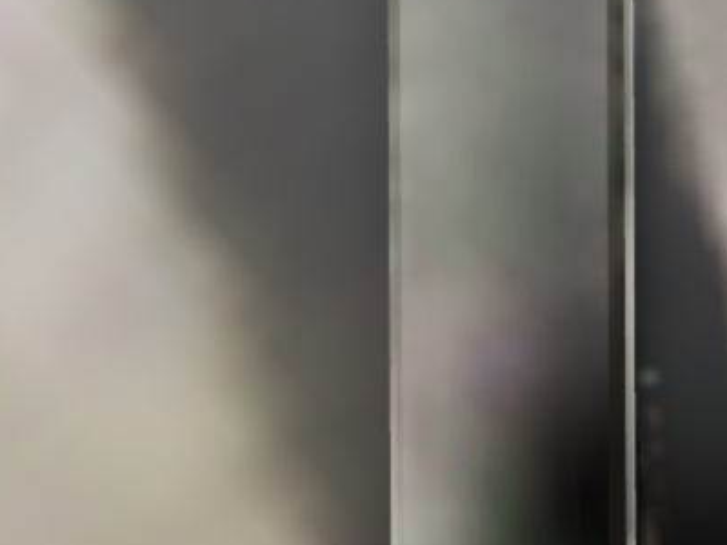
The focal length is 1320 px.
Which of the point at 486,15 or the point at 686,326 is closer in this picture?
the point at 486,15

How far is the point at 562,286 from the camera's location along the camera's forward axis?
8.2 cm

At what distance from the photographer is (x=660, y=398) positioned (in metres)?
0.117

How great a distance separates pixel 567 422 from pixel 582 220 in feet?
0.042

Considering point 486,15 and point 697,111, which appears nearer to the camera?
point 486,15

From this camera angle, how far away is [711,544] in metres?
0.117

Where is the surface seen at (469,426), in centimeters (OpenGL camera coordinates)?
(0.7, -1.0, -8.4)

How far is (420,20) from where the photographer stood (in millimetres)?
85

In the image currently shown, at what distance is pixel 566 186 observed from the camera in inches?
3.24

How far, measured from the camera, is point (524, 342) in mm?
83

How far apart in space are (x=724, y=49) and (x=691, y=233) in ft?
0.054

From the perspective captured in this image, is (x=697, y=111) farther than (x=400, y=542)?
Yes

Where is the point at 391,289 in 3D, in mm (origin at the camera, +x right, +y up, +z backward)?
(2, -1, -86)

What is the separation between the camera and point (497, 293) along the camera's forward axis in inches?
3.28

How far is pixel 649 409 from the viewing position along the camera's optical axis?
0.385 feet

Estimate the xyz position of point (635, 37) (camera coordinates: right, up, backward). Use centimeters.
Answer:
(2.4, 2.1, -11.7)

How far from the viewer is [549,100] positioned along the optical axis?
82 millimetres
